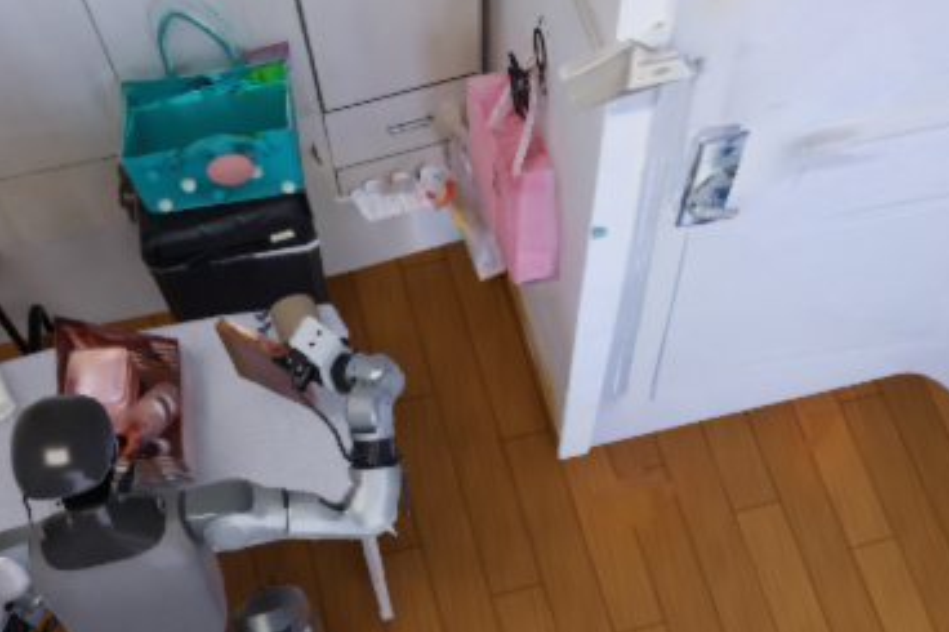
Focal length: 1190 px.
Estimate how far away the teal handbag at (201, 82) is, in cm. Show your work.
Actual span ~ 34.8 cm
Edge pixels: (194, 15), (215, 203)
Span in the image = sqrt((215 - 194)**2 + (203 - 15)**2) = 189 px
Depth = focal length * actual span / span in the image = 1190 * 34.8 / 189 = 219.1 cm
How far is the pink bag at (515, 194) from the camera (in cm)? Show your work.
Actual span ~ 41.7 cm
Edge pixels: (495, 72), (531, 283)
Span in the image = sqrt((531 - 495)**2 + (283 - 72)**2) = 214 px
Depth = focal length * actual span / span in the image = 1190 * 41.7 / 214 = 231.9 cm
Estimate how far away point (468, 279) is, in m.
3.014
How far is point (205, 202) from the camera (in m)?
2.305
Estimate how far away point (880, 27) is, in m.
1.786
